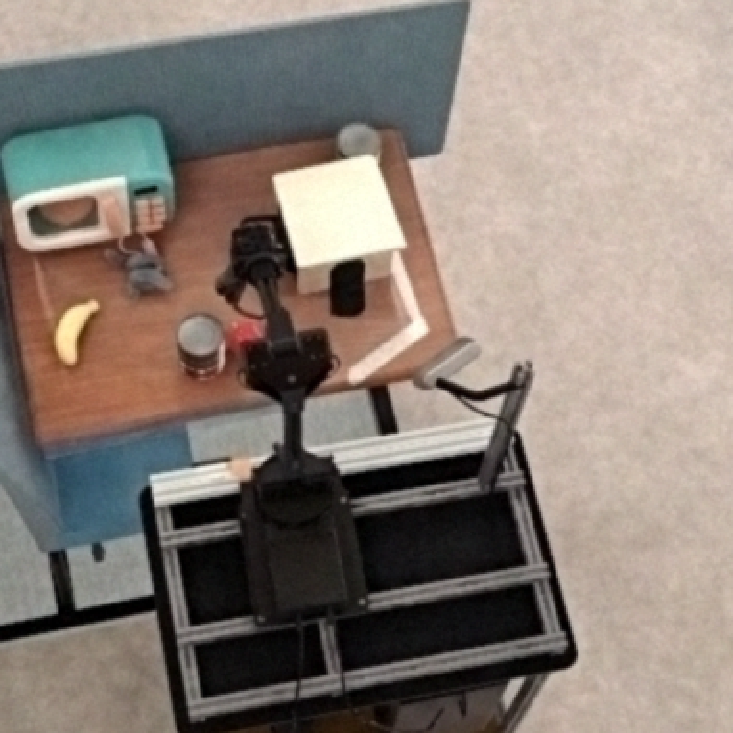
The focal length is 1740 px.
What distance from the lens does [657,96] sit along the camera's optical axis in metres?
3.391

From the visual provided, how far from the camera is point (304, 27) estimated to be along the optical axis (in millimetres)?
2281

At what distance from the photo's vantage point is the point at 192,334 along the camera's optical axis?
90.47 inches

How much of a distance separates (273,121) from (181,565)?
0.648 m

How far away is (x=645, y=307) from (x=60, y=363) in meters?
1.256

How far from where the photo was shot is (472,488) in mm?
2308

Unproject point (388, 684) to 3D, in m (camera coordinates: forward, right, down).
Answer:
(2.229, 0.028, 0.407)

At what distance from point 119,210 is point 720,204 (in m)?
1.375

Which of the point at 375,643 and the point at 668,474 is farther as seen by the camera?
the point at 668,474

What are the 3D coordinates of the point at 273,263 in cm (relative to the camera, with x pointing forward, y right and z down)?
(210.5, -11.3, -12.4)

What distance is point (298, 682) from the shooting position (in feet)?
7.049

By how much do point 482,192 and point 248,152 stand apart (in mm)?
858

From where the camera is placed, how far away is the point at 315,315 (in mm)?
2407

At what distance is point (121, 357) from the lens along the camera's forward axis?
236.2cm

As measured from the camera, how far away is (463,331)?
3.151 m

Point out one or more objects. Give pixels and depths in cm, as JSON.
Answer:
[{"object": "cream wooden box", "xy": [355, 233], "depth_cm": 234.9}]

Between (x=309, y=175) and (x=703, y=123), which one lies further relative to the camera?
(x=703, y=123)

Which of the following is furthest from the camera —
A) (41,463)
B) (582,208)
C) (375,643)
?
(582,208)
